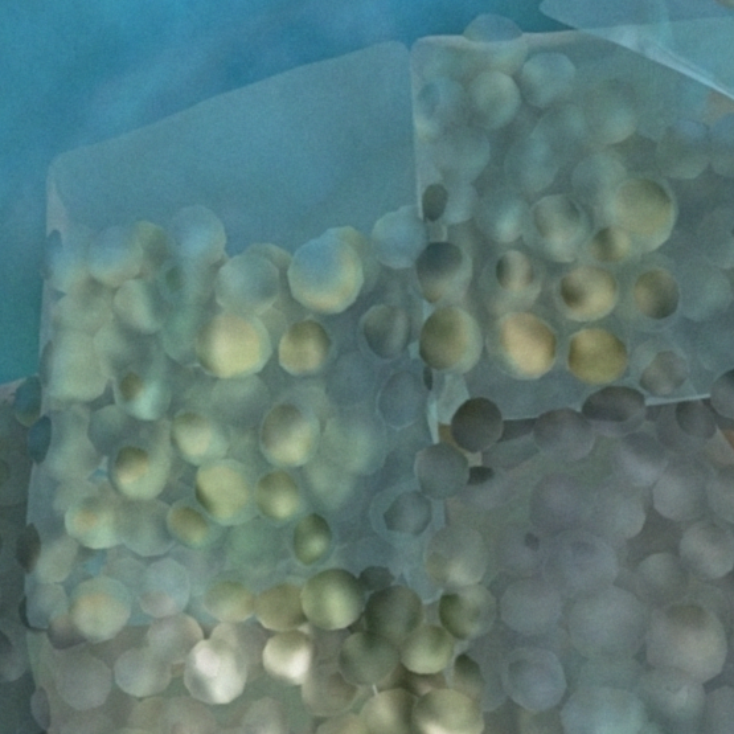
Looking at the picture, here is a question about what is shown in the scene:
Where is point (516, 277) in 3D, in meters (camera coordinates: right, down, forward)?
(0.016, -0.009, 0.168)

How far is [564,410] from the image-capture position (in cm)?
17.0

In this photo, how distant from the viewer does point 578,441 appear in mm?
168

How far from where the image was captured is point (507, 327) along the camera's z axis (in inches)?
6.53

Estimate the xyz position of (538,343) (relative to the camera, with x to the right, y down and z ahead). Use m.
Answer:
(0.018, -0.002, 0.165)

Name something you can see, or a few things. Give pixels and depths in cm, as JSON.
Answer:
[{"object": "sealed pea bag", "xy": [246, 258], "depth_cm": 16.9}]

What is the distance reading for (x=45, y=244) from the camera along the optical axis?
0.180 metres

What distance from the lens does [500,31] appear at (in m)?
0.181

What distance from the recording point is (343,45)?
22.0 cm

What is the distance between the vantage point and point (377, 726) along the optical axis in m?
0.159

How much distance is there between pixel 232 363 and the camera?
16.6 cm
